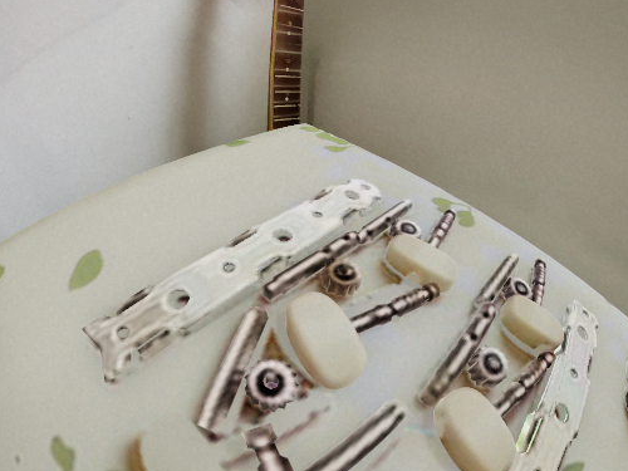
Can you measure pixel (x=191, y=302) to the string post at (x=328, y=462)? (Unit: mm) Answer in JSON.
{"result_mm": 45}

Can you measure pixel (x=300, y=270) to the tuner strip at (x=255, y=245)? (Unit: mm) Answer in JSON.
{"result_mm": 15}

Can you measure pixel (x=181, y=273) to pixel (x=501, y=319)? (Unit: mm) Answer in JSON.
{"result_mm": 90}

Can you measure pixel (x=342, y=250) to pixel (x=285, y=243)? (Unit: mm) Answer in JSON.
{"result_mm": 16}

what is distance of the tuner strip at (x=255, y=245) to the camera
(Unit: mm) Answer in JSON.
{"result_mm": 80}

